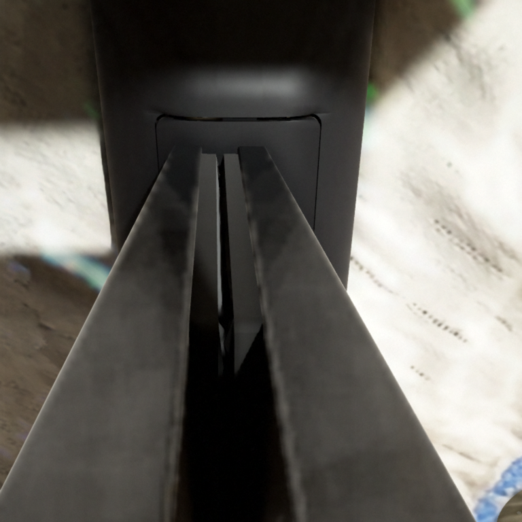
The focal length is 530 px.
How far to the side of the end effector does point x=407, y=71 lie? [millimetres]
Something like 35 millimetres right.

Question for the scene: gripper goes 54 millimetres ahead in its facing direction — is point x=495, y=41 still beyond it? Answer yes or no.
No.

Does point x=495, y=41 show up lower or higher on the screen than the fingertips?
In the shot, point x=495, y=41 appears higher than the fingertips.

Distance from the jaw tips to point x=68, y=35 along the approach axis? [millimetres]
Roughly 28 millimetres.

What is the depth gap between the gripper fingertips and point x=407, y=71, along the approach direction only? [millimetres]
27 millimetres in the pointing direction.

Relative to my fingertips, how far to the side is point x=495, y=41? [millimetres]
50 millimetres right, approximately.

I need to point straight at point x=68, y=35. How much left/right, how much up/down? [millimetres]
Adjust 25 millimetres left and 25 millimetres up.

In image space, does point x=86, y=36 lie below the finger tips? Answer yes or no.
No.

